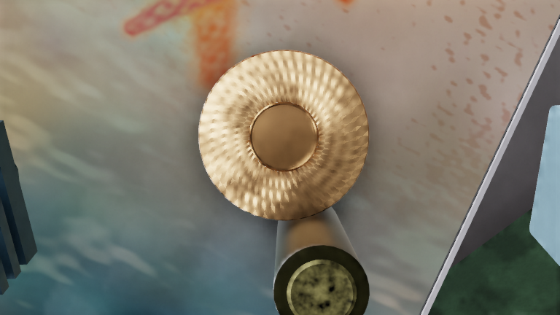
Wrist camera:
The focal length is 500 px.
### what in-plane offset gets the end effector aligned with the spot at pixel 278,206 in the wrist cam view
0.1 cm right and 4.1 cm down

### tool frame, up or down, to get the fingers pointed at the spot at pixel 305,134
down

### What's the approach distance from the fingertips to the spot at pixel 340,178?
7.0 cm

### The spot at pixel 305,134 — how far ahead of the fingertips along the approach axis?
7.4 cm

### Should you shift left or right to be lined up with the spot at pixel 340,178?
right

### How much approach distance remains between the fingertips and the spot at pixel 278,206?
6.8 cm

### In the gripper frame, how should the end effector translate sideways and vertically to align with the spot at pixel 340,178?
2.0 cm right and 3.2 cm down

